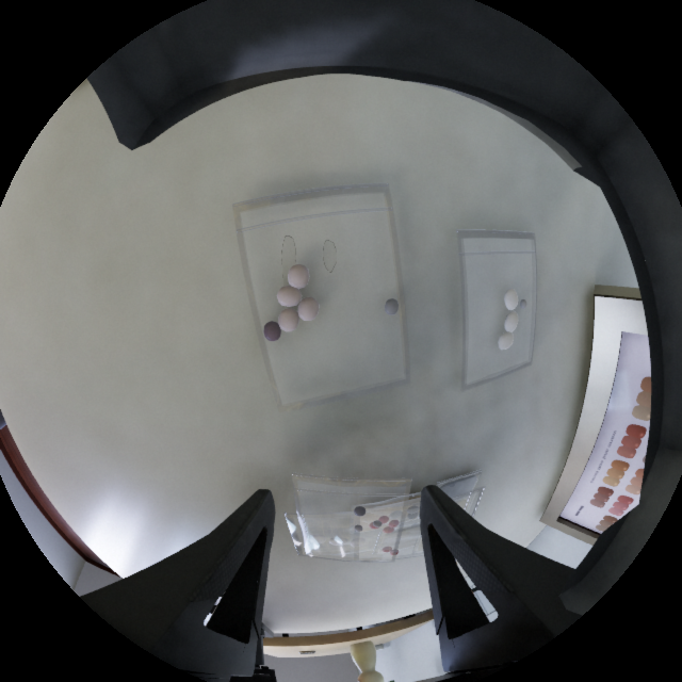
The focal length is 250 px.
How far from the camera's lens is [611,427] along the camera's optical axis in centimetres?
10.0

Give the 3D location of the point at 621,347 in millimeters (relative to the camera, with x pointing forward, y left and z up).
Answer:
(84, -172, -4)

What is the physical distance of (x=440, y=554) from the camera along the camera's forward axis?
0.202 feet

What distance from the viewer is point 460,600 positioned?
0.149 feet

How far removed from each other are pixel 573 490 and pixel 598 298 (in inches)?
7.66

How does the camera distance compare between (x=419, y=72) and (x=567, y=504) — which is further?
(x=567, y=504)

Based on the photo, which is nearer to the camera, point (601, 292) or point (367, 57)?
point (367, 57)

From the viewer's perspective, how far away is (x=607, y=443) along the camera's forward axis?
103 millimetres

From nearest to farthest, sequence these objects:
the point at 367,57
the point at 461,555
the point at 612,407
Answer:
1. the point at 367,57
2. the point at 461,555
3. the point at 612,407

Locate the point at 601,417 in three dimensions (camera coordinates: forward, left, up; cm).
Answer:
(10.2, -18.2, -5.3)

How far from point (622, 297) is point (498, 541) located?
138mm

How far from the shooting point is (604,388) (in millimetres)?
97

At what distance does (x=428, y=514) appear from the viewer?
73 mm

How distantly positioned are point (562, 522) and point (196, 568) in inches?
13.33

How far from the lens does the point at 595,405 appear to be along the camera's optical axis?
0.348ft

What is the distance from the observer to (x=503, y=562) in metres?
0.033

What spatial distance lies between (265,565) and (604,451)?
24.0 centimetres
